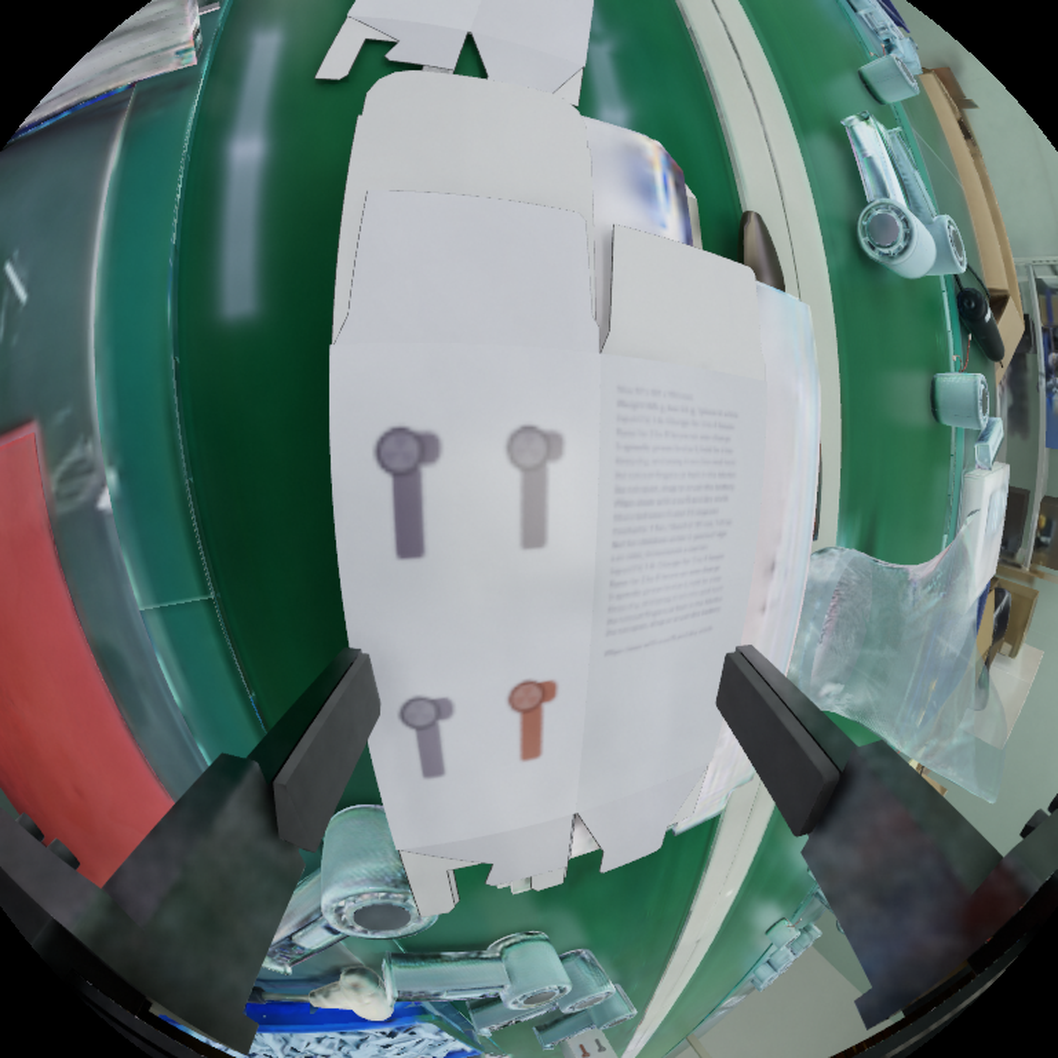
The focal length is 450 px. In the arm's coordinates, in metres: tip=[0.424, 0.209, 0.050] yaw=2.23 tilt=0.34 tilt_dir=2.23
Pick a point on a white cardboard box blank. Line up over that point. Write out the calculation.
White cardboard box blank: at (551, 612)
Spot straight below the gripper: (510, 631)
Offset right in the image: about 0.012 m
Offset up in the image: about 0.004 m
Image right, in the arm's axes = (cos(yaw), sin(yaw)) = (cos(2.23), sin(2.23)) = (-0.612, 0.790)
Image up, in the arm's axes = (-sin(yaw), cos(yaw)) = (-0.790, -0.612)
Move = offset right * image right + offset up * image up = 0.012 * (-0.612, 0.790) + 0.004 * (-0.790, -0.612) = (-0.011, 0.007) m
Goal = tip + move = (0.424, 0.209) + (-0.011, 0.007) = (0.413, 0.216) m
Distance to move = sqrt((-0.011)^2 + 0.007^2) = 0.013 m
Lined up before the move (within 0.02 m)? 0.013 < 0.02, so yes
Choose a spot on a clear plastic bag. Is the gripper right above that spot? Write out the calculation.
Clear plastic bag: at (916, 700)
Spot straight below the gripper: (510, 631)
Offset right in the image: about 0.227 m
Offset up in the image: about -0.081 m
Image right, in the arm's axes = (cos(yaw), sin(yaw)) = (cos(2.23), sin(2.23)) = (-0.612, 0.790)
Image up, in the arm's axes = (-sin(yaw), cos(yaw)) = (-0.790, -0.612)
Move = offset right * image right + offset up * image up = 0.227 * (-0.612, 0.790) + (-0.081) * (-0.790, -0.612) = (-0.075, 0.229) m
Goal = tip + move = (0.424, 0.209) + (-0.075, 0.229) = (0.349, 0.438) m
Distance to move = sqrt((-0.075)^2 + 0.229^2) = 0.241 m
Lined up (within 0.02 m)? 0.241 >= 0.02, so no
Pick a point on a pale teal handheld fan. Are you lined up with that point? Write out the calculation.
Pale teal handheld fan: at (536, 984)
Spot straight below the gripper: (510, 631)
Offset right in the image: about 0.021 m
Offset up in the image: about -0.347 m
Image right, in the arm's axes = (cos(yaw), sin(yaw)) = (cos(2.23), sin(2.23)) = (-0.612, 0.790)
Image up, in the arm's axes = (-sin(yaw), cos(yaw)) = (-0.790, -0.612)
Move = offset right * image right + offset up * image up = 0.021 * (-0.612, 0.790) + (-0.347) * (-0.790, -0.612) = (0.261, 0.229) m
Goal = tip + move = (0.424, 0.209) + (0.261, 0.229) = (0.685, 0.438) m
Distance to move = sqrt(0.261^2 + 0.229^2) = 0.347 m
Lined up (within 0.02 m)? 0.347 >= 0.02, so no
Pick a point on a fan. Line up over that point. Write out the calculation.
Fan: at (886, 230)
Spot straight below the gripper: (510, 631)
Offset right in the image: about 0.315 m
Offset up in the image: about 0.230 m
Image right, in the arm's axes = (cos(yaw), sin(yaw)) = (cos(2.23), sin(2.23)) = (-0.612, 0.790)
Image up, in the arm's axes = (-sin(yaw), cos(yaw)) = (-0.790, -0.612)
Move = offset right * image right + offset up * image up = 0.315 * (-0.612, 0.790) + 0.230 * (-0.790, -0.612) = (-0.374, 0.108) m
Goal = tip + move = (0.424, 0.209) + (-0.374, 0.108) = (0.050, 0.317) m
Distance to move = sqrt((-0.374)^2 + 0.108^2) = 0.389 m
Lined up before the move (within 0.02 m)? 0.389 >= 0.02, so no
